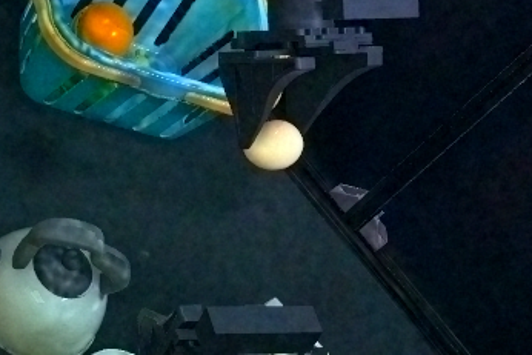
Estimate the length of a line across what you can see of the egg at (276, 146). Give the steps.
Actual size ≈ 4.6 cm
Opposite edges: (260, 167), (293, 126)
Size in the image = √((293 − 260)² + (167 − 126)²) = 53 px
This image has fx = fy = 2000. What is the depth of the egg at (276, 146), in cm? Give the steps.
Distance = focal length × actual size / size in the image = 2000 × 4.6 / 53 = 173.6 cm
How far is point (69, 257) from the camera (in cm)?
171.6
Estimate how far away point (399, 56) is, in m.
1.996
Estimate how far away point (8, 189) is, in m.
1.847
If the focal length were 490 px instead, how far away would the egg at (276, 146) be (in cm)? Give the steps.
Distance = focal length × actual size / size in the image = 490 × 4.6 / 53 = 42.5 cm
